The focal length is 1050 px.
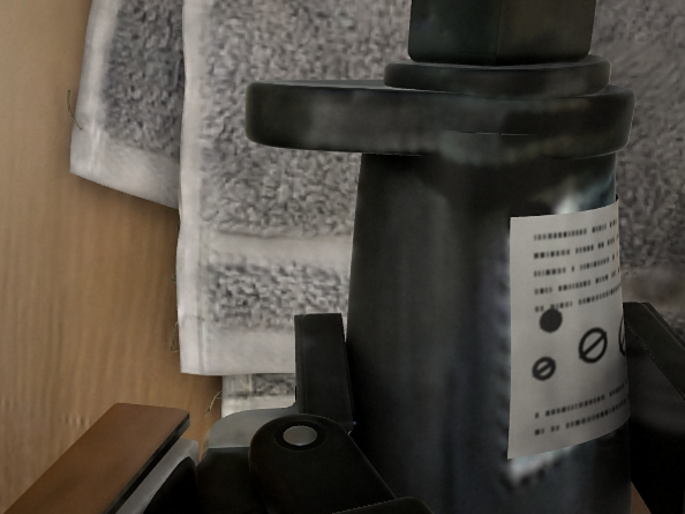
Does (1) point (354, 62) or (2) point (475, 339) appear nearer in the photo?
(2) point (475, 339)

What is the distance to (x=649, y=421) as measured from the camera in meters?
0.148

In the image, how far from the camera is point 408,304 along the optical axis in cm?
14.0

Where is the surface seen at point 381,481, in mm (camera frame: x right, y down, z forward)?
(4, 24, 113)

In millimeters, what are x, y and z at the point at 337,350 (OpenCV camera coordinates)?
(-1, 13, 150)

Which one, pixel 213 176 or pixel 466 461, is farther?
pixel 213 176

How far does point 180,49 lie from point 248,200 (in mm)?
40

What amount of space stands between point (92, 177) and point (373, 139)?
14.5 cm

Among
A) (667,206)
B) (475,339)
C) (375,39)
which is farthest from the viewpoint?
(667,206)

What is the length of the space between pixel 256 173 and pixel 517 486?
126 millimetres

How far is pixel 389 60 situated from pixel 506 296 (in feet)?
0.375

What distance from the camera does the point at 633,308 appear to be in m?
0.163

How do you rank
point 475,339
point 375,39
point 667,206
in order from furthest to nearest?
1. point 667,206
2. point 375,39
3. point 475,339

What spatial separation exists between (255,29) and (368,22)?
0.085 ft

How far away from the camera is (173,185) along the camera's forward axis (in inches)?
10.42

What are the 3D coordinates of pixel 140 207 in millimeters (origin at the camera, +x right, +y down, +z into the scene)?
(-52, -13, 271)

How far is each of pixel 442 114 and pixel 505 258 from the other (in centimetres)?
2.0

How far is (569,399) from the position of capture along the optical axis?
14.4cm

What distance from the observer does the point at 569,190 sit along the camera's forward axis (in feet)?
0.454

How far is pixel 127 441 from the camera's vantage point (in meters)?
0.112

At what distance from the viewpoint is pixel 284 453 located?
0.118m

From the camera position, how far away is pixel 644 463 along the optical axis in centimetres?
15.1
